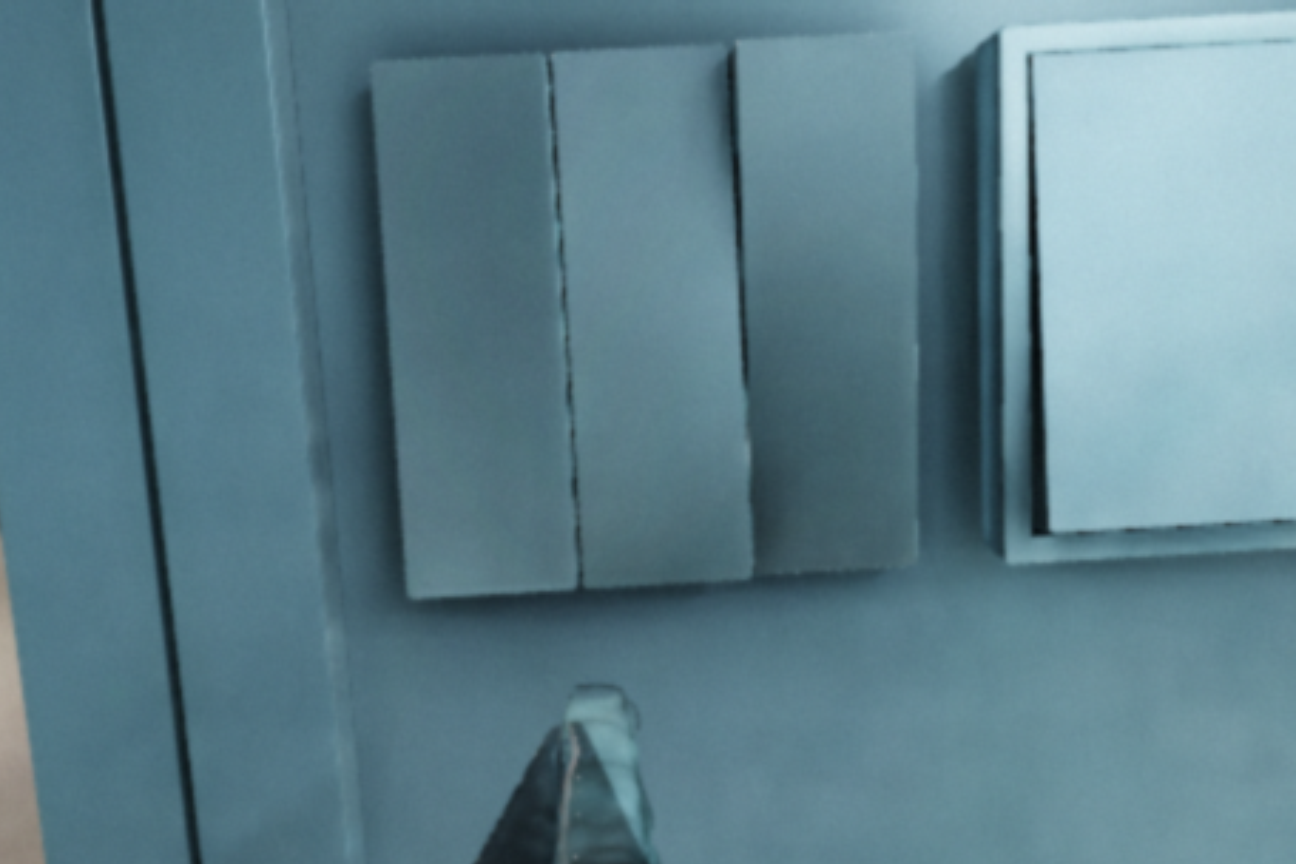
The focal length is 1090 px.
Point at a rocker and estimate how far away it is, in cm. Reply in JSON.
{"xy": [669, 217], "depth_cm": 17.3}
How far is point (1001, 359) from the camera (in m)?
0.175
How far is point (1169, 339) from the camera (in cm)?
17.2
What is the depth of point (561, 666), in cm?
19.2
